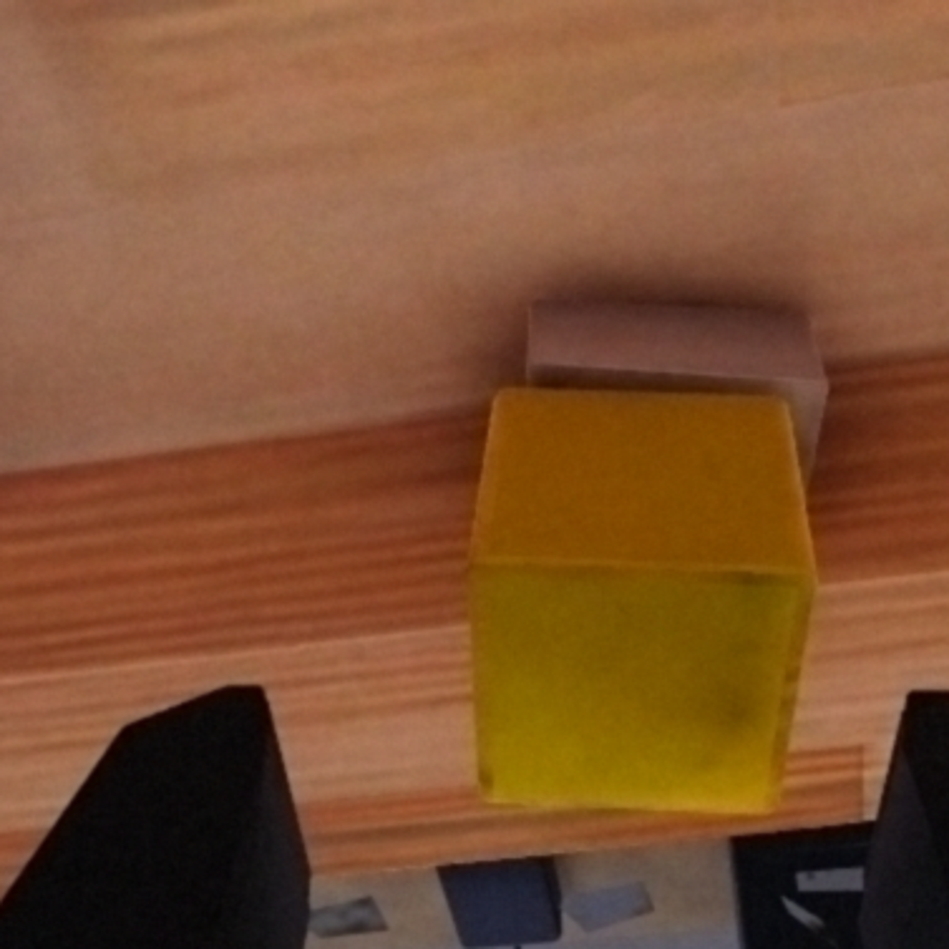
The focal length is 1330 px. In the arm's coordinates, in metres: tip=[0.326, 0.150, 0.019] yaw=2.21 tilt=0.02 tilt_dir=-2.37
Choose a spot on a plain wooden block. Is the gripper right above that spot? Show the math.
Plain wooden block: at (560, 348)
Where the gripper would land: (583, 669)
Error right in the picture ~ -0.002 m
Error up in the picture ~ 0.013 m
Picture right, in the arm's axes = (cos(yaw), sin(yaw)) = (cos(2.21), sin(2.21)) = (-0.597, 0.803)
Picture up, in the arm's axes = (-sin(yaw), cos(yaw)) = (-0.803, -0.597)
Move = error right * picture right + error up * picture up = -0.002 * (-0.597, 0.803) + 0.013 * (-0.803, -0.597) = (-0.009, -0.009) m
New position = tip + move = (0.326, 0.150) + (-0.009, -0.009) = (0.317, 0.141) m
Length of the move = sqrt((-0.009)**2 + (-0.009)**2) = 0.013 m
Lined up (within 0.02 m)? 0.013 < 0.02, so yes
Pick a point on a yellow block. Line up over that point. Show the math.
Yellow block: at (645, 550)
Where the gripper would land: (583, 669)
Error right in the picture ~ 0.006 m
Error up in the picture ~ 0.011 m
Picture right, in the arm's axes = (cos(yaw), sin(yaw)) = (cos(2.21), sin(2.21)) = (-0.597, 0.803)
Picture up, in the arm's axes = (-sin(yaw), cos(yaw)) = (-0.803, -0.597)
Move = error right * picture right + error up * picture up = 0.006 * (-0.597, 0.803) + 0.011 * (-0.803, -0.597) = (-0.012, -0.002) m
New position = tip + move = (0.326, 0.150) + (-0.012, -0.002) = (0.314, 0.148) m
Length of the move = sqrt((-0.012)**2 + (-0.002)**2) = 0.012 m
Already lined up (within 0.02 m)? 0.012 < 0.02, so yes
